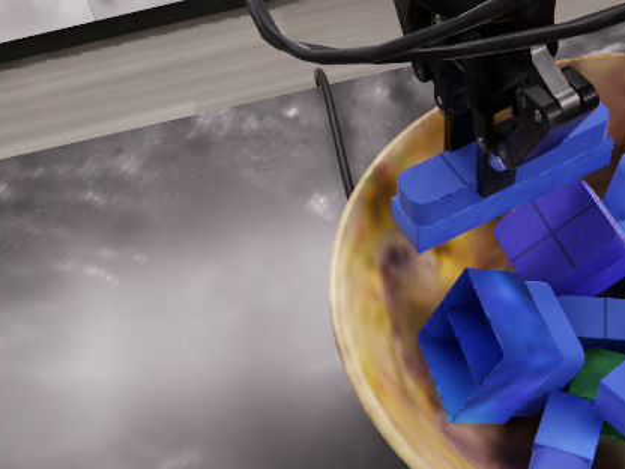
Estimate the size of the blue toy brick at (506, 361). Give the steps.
True size ≈ 9.4 cm
Endpoints: (469, 267), (528, 416)
Size in pixels = √((528 - 469)² + (416 - 267)²) = 160 px
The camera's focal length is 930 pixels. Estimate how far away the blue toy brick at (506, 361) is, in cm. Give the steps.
Distance = focal length · true size / size in pixels = 930 · 9.4 / 160 = 54.6 cm
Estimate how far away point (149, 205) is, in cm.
69.8
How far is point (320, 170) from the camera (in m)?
0.69
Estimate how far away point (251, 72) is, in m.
2.27
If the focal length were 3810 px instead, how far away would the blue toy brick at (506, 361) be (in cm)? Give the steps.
Distance = focal length · true size / size in pixels = 3810 · 9.4 / 160 = 223.8 cm
